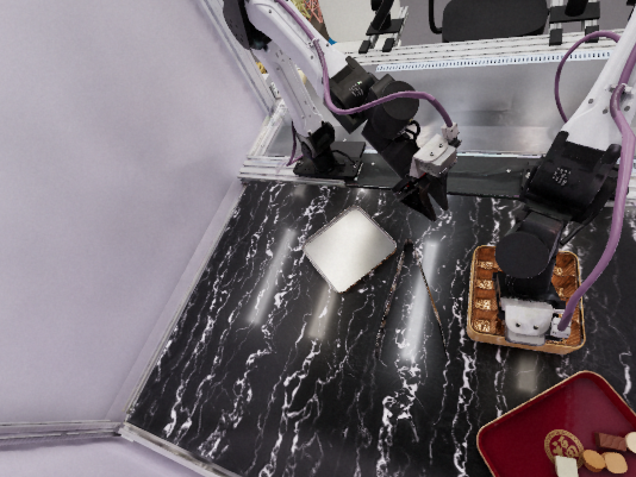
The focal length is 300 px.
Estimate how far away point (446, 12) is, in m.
1.576
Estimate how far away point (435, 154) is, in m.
0.418
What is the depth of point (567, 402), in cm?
50.4
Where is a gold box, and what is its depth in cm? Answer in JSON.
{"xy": [497, 339], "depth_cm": 53.8}
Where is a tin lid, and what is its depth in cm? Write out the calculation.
Pixel: (354, 232)
Endpoints: (318, 272), (378, 223)
Span in the image = √((378 - 318)² + (272 - 223)²) = 77 px
Physical span ≈ 19.4 cm
Distance from the camera = focal length × physical span / span in the image = 300 × 19.4 / 77 = 75.6 cm
